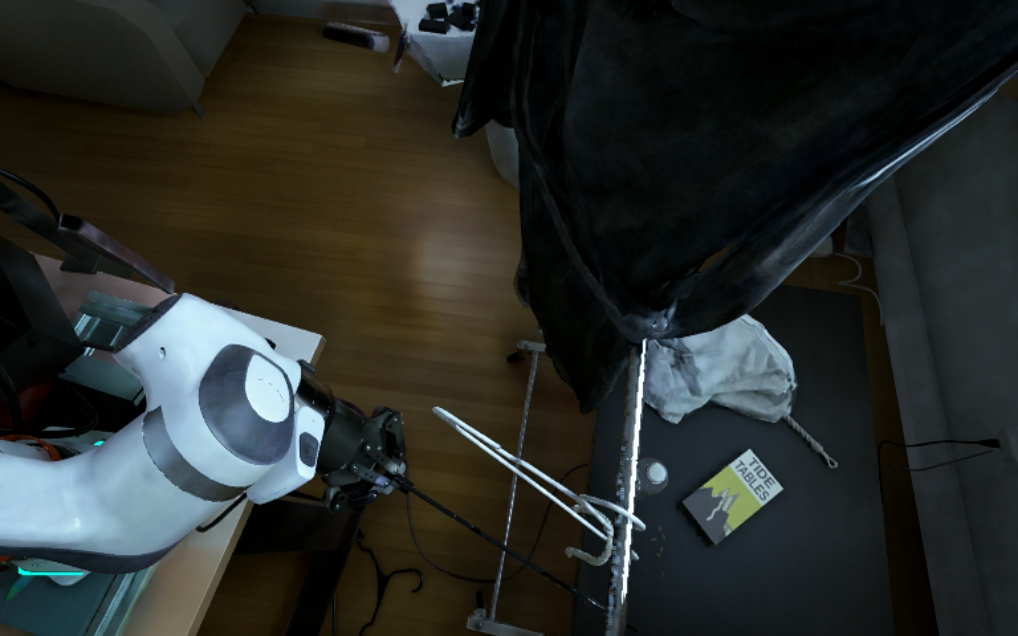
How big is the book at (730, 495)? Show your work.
Actual size ≈ 17.9 cm
Opposite edges: (695, 524), (766, 468)
Size in the image = √((766 - 695)² + (524 - 468)²) = 90 px
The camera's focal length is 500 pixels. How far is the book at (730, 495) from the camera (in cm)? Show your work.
Distance from the camera = focal length × actual size / size in the image = 500 × 17.9 / 90 = 99.4 cm
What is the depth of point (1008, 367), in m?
1.174
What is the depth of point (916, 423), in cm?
142.6
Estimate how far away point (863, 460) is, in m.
0.999
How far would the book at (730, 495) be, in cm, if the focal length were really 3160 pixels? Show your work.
Distance from the camera = focal length × actual size / size in the image = 3160 × 17.9 / 90 = 628.5 cm
